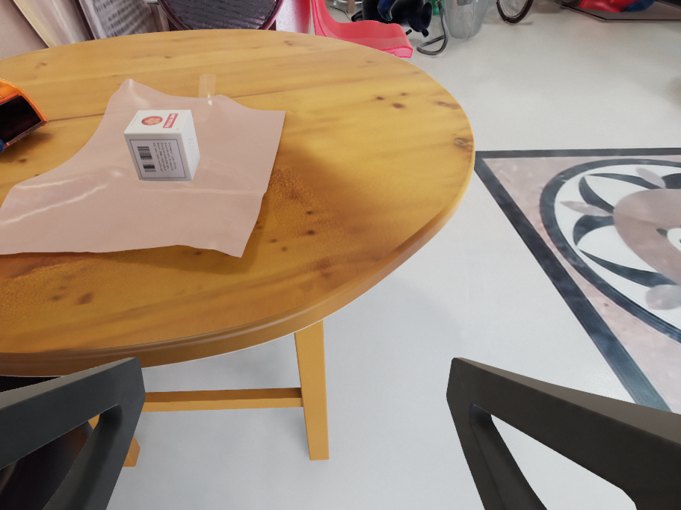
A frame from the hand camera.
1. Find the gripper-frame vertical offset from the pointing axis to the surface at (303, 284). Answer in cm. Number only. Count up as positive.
-2.1
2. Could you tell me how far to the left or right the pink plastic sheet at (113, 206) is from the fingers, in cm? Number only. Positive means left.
14.1
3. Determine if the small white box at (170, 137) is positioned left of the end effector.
Yes
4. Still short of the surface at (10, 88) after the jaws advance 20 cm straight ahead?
Yes
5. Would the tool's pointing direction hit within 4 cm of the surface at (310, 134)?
No
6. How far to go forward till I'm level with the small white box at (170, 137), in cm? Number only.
22.4
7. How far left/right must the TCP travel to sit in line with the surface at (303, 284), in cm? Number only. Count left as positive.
-0.4
